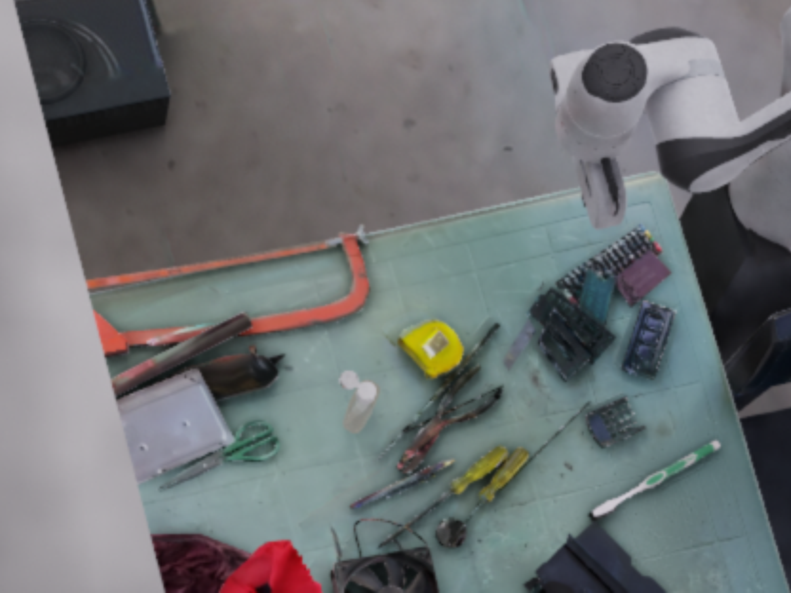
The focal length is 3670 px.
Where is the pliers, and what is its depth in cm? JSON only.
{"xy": [424, 441], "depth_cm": 446.0}
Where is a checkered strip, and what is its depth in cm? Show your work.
Position in the image: (628, 253)
Edge pixels: (566, 296), (652, 237)
Span in pixels = sqrt((652 - 566)^2 + (296 - 237)^2) = 104 px
Physical span: about 13.6 cm
Depth = focal length * physical span / span in pixels = 3670 * 13.6 / 104 = 479.9 cm
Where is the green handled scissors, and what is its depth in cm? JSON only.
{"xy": [210, 462], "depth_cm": 442.4}
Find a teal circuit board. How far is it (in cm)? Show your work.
Position in the image: (588, 303)
Edge pixels: (590, 317), (600, 275)
Span in pixels = sqrt((600 - 590)^2 + (317 - 275)^2) = 43 px
Physical span: about 5.3 cm
Depth = focal length * physical span / span in pixels = 3670 * 5.3 / 43 = 452.3 cm
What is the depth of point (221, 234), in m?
5.29
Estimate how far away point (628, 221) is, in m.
4.59
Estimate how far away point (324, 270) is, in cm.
452.4
